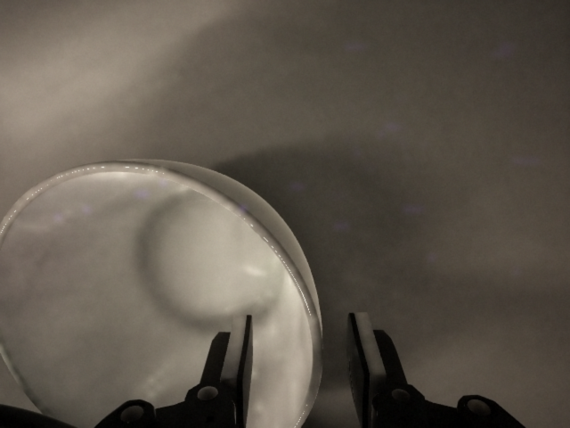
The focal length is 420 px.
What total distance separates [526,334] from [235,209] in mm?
164

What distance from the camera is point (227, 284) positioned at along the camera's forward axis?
0.219 meters

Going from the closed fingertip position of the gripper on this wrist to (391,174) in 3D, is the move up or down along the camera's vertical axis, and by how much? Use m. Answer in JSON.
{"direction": "up", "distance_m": 0.063}

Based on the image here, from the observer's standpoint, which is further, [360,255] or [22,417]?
[360,255]

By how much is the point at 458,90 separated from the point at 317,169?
0.069m

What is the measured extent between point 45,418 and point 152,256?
100 mm

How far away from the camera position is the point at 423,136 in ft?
0.606

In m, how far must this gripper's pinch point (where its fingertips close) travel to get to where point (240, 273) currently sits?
0.066

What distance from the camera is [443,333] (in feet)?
0.693

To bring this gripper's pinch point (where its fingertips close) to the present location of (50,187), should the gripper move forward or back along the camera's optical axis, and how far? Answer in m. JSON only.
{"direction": "back", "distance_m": 0.018}

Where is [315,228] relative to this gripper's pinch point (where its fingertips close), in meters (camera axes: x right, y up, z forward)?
(0.010, 0.037, 0.049)

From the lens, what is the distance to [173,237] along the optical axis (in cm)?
21.7

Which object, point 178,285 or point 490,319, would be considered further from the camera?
point 178,285

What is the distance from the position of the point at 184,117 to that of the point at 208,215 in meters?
0.049

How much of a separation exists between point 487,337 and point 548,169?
0.282 feet

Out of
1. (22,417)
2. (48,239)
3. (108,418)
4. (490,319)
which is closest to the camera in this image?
(108,418)

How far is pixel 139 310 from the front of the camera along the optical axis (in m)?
0.219

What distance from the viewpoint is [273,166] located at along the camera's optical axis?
20.2 centimetres

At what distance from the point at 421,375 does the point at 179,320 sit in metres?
0.133

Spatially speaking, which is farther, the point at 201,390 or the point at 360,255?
the point at 360,255

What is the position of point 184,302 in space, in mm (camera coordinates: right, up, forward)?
(-55, -48, 228)

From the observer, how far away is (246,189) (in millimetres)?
154

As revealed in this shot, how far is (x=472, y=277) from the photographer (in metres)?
0.200

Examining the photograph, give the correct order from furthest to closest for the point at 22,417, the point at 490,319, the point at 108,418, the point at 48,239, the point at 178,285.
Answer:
1. the point at 178,285
2. the point at 490,319
3. the point at 48,239
4. the point at 22,417
5. the point at 108,418

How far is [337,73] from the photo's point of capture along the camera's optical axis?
183mm

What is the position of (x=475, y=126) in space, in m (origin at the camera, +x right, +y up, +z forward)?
(0.082, 0.038, 0.179)

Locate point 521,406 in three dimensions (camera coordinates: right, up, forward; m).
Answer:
(0.122, -0.099, 0.215)
